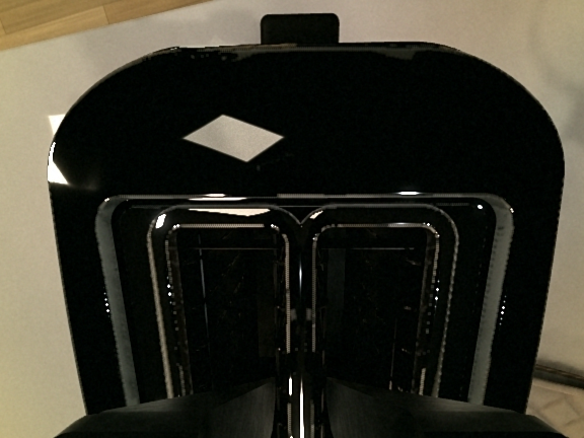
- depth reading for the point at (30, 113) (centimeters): 25
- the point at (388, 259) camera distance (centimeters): 14
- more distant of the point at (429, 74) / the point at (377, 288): point at (377, 288)
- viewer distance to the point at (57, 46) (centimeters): 24
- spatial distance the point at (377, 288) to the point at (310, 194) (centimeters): 10
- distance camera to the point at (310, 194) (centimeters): 8
